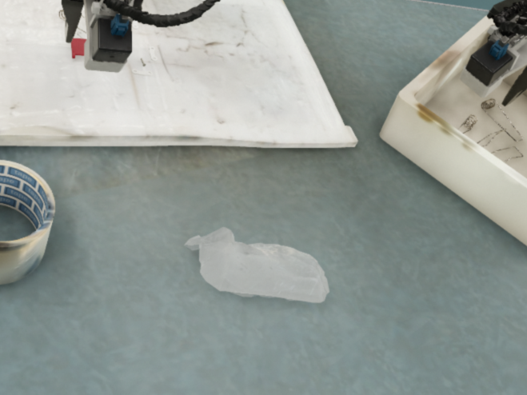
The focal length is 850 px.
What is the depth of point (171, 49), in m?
0.882
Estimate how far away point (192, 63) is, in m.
0.877
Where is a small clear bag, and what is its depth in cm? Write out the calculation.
Position in the image: (241, 278)
Edge pixels: (187, 248), (329, 291)
Size in pixels = √((329 - 187)² + (291 - 248)²) = 148 px
Physical size ≈ 12.4 cm
Distance = focal length × physical size / size in pixels = 850 × 12.4 / 148 = 71.2 cm
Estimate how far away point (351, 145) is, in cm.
86.1
